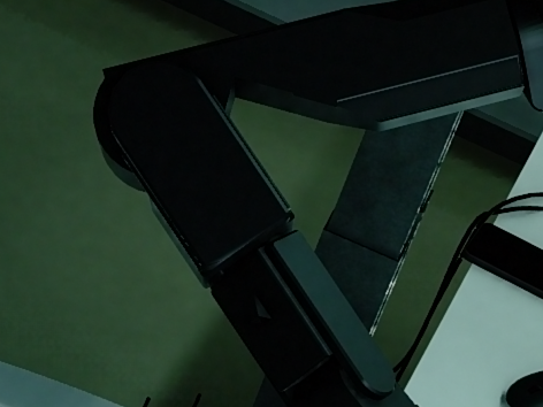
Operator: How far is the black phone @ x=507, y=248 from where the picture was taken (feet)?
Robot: 10.3 ft
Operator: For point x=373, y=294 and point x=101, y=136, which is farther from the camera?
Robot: point x=373, y=294
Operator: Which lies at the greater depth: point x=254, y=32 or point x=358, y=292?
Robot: point x=358, y=292
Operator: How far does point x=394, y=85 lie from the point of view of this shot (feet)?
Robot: 7.8 ft
